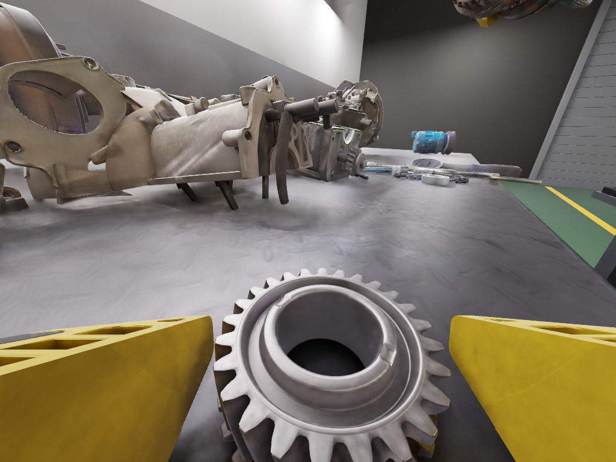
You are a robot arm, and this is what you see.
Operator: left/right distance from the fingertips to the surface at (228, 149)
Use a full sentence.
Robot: Laterally, the surface at (228, 149) lies away from the gripper tips by 8.3 centimeters left.
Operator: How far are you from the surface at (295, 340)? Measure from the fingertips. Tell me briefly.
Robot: Distance from the fingertips to the surface at (295, 340): 1.9 centimeters.
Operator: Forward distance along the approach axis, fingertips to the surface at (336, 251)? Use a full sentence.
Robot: To be level with the surface at (336, 251), the gripper must still advance 10.1 centimeters.
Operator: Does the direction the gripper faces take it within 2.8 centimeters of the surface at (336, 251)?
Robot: yes
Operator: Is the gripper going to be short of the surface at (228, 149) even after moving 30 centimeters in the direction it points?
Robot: no
